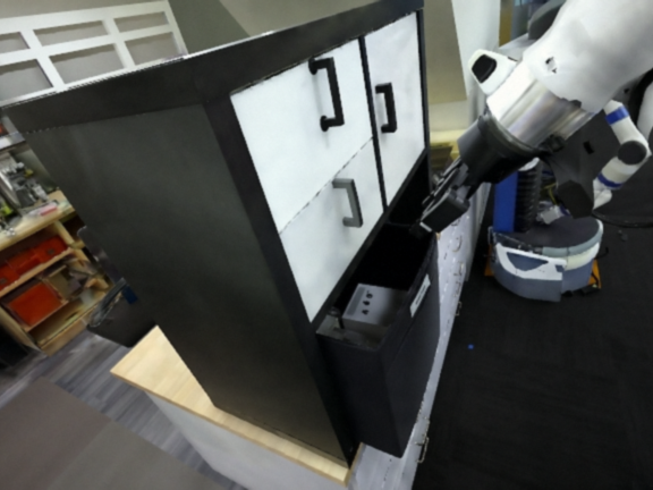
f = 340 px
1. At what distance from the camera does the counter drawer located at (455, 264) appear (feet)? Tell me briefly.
Estimated at 5.5ft.
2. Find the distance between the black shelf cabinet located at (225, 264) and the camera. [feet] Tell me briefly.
Maybe 1.5ft.
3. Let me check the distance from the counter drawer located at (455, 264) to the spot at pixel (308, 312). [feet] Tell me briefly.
About 4.4ft.
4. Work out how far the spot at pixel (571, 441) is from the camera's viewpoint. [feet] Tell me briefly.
I'd say 4.6ft.
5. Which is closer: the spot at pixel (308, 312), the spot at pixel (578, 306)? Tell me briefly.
Looks like the spot at pixel (308, 312).
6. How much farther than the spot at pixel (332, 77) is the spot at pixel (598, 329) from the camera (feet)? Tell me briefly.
The spot at pixel (598, 329) sits 4.4ft further back.
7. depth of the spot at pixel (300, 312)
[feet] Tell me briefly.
Close to 1.6ft.
